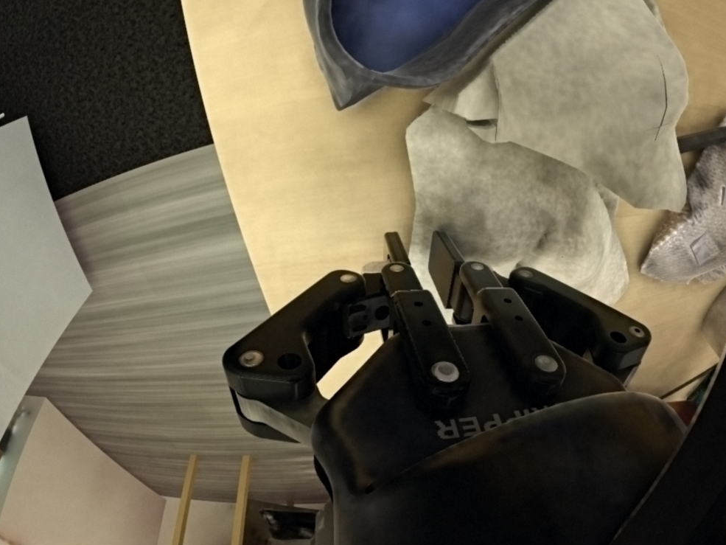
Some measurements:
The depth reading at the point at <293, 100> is 5.9 inches.
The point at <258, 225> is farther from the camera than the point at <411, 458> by 4.9 inches.
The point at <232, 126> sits 6.1 inches from the camera.
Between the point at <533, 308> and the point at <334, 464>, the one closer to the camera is the point at <334, 464>.
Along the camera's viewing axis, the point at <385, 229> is 7.6 inches out.
